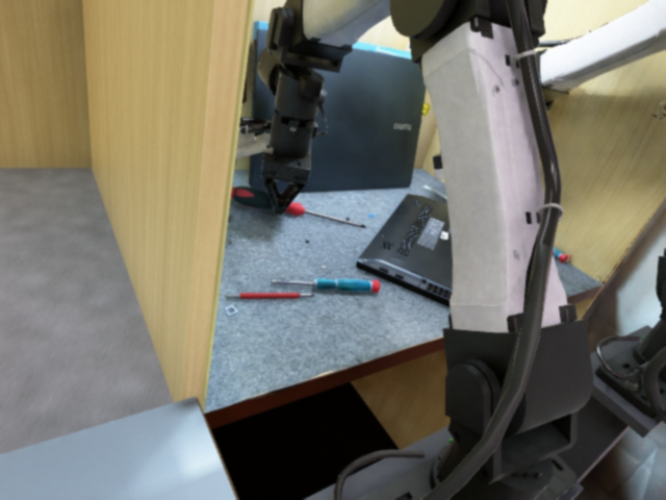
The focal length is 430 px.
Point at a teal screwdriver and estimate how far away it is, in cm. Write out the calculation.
Location: (375, 286)
Edges: (270, 282), (379, 286)
Span in the image = sqrt((379 - 270)^2 + (286 - 282)^2) = 109 px
Real span: about 13.4 cm
Distance = focal length * real span / span in the image = 430 * 13.4 / 109 = 52.9 cm
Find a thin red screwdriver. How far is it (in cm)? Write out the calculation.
Location: (295, 294)
Edges: (224, 295), (314, 295)
Span in the image = 314 - 224 = 90 px
Real span: about 10.1 cm
Distance = focal length * real span / span in the image = 430 * 10.1 / 90 = 48.3 cm
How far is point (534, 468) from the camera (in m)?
0.28
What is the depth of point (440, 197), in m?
0.88
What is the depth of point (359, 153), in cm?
77.9
